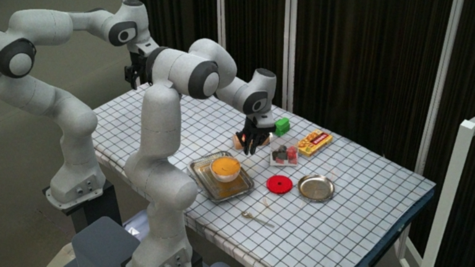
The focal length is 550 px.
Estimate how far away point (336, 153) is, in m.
2.223
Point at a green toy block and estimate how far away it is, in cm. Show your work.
Location: (284, 127)
Endpoints: (279, 136), (284, 117)
Apparent size = √((284 − 279)² + (136 − 117)²) = 20 px
True size ≈ 8.3 cm
Distance from the camera = focal length × true size ÷ apparent size = 550 × 8.3 ÷ 20 = 228.2 cm
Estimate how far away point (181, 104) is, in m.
2.527
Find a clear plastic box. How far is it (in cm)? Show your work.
Location: (282, 150)
Endpoints: (270, 151), (298, 152)
Apparent size = √((298 − 270)² + (152 − 151)²) = 28 px
True size ≈ 10.6 cm
Distance from the camera = focal length × true size ÷ apparent size = 550 × 10.6 ÷ 28 = 208.2 cm
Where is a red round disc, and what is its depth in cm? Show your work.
Location: (283, 183)
Endpoints: (266, 184), (292, 184)
Apparent size = 292 − 266 = 26 px
True size ≈ 9.7 cm
Distance from the camera = focal length × true size ÷ apparent size = 550 × 9.7 ÷ 26 = 205.2 cm
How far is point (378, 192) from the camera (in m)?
2.044
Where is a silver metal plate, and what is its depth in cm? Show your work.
Location: (313, 182)
Endpoints: (297, 187), (335, 187)
Apparent size = 335 − 297 = 38 px
True size ≈ 13.9 cm
Distance from the camera = focal length × true size ÷ apparent size = 550 × 13.9 ÷ 38 = 201.2 cm
